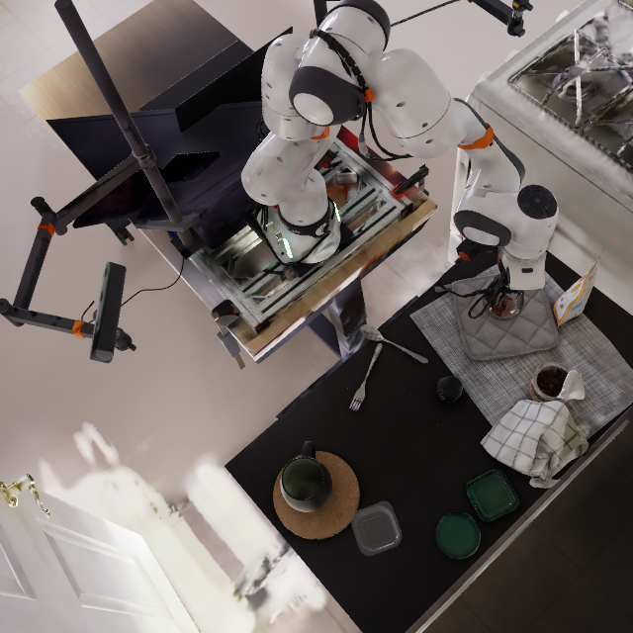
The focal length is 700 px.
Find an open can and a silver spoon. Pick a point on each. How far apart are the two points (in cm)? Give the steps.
Open can: pixel (570, 382), depth ≈ 146.0 cm
Silver spoon: pixel (371, 330), depth ≈ 163.9 cm
Difference across the image ≈ 41.2 cm
Depth difference = 163.9 - 146.0 = 17.9 cm
Distance = √(difference across the image² + depth difference²) = √(41.2² + 17.9²) = 44.9 cm
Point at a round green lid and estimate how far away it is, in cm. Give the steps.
Location: (450, 537)
Edge pixels: (441, 518), (474, 551)
Apparent size = √((474 - 441)² + (551 - 518)²) = 47 px
Real size ≈ 9.0 cm
Depth = focal length · real size / apparent size = 700 · 9.0 / 47 = 134.0 cm
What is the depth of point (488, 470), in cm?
147.3
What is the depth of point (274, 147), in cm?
135.8
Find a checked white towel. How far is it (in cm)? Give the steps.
Location: (528, 431)
Edge pixels: (512, 468), (566, 408)
Apparent size = √((566 - 512)² + (468 - 408)²) = 81 px
Real size ≈ 16.5 cm
Depth = focal length · real size / apparent size = 700 · 16.5 / 81 = 142.6 cm
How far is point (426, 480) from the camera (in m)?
1.48
